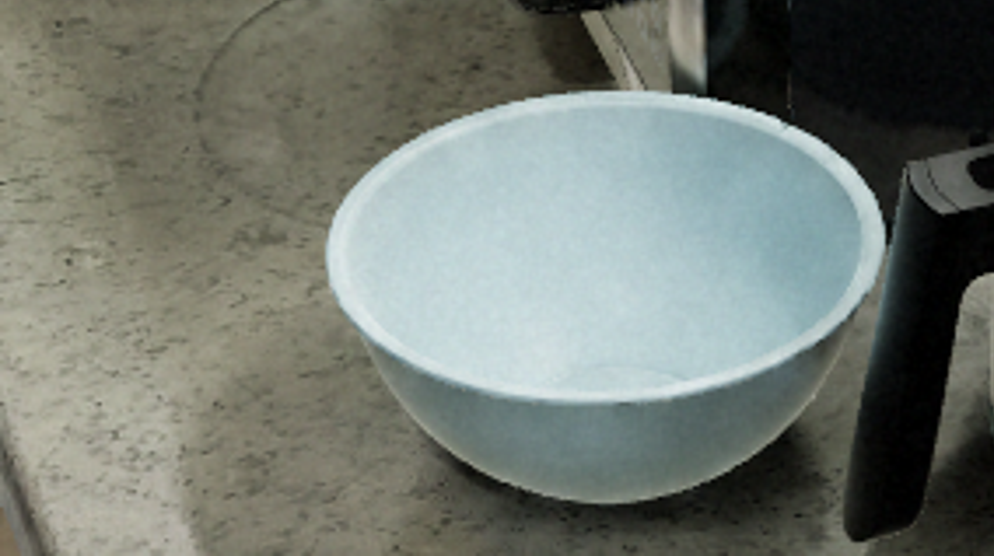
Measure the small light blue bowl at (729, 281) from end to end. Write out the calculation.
Physical size: about 17.3 cm
Endpoints: (336, 297), (864, 297)
Apparent size = 864 - 336 = 528 px
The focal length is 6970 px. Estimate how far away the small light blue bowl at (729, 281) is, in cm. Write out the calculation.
Distance from the camera = focal length * physical size / apparent size = 6970 * 17.3 / 528 = 228.4 cm
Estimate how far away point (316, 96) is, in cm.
254.0
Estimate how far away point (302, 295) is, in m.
2.43
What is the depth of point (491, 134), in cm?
237.6
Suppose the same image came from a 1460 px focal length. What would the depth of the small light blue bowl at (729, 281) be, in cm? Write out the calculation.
Distance from the camera = focal length * physical size / apparent size = 1460 * 17.3 / 528 = 47.8 cm
